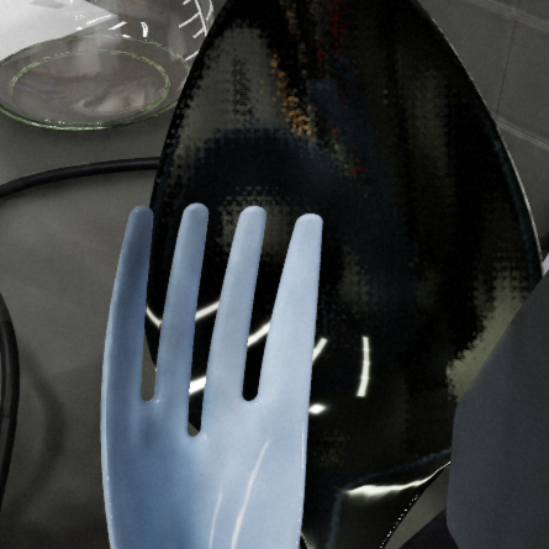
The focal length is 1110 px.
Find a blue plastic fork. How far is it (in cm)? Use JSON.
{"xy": [183, 506], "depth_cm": 14.5}
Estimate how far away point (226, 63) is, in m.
0.153
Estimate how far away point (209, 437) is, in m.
0.146
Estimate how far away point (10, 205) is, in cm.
51.9
